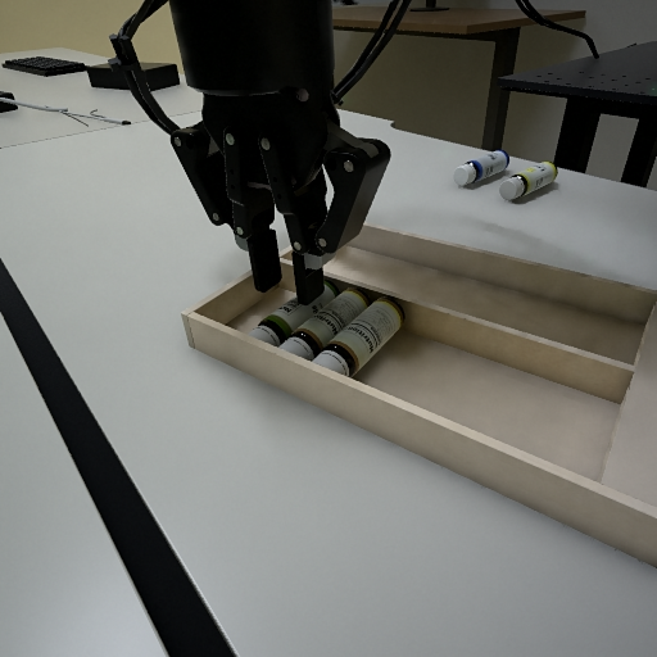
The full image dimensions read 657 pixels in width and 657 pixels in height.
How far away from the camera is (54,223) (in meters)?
0.508

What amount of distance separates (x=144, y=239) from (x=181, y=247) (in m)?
0.045

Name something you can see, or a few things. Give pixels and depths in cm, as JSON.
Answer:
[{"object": "white bottle", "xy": [348, 345], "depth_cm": 27.7}]

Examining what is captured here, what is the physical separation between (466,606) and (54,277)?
38.9 cm

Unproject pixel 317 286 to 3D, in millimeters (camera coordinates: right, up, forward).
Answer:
(-7, 26, 312)

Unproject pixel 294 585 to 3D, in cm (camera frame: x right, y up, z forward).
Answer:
(-1.3, -10.2, 19.6)

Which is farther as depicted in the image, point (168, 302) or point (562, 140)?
point (562, 140)

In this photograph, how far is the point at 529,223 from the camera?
18.20 inches

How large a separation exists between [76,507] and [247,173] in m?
0.190

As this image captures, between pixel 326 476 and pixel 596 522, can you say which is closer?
pixel 596 522

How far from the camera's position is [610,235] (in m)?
0.436

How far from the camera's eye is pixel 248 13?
0.204 meters

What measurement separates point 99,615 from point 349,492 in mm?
111

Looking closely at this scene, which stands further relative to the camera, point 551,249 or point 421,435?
point 551,249

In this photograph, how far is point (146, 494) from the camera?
233mm

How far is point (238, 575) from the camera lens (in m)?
0.200

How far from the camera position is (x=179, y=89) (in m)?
1.131

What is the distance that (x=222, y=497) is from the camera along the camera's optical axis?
230mm
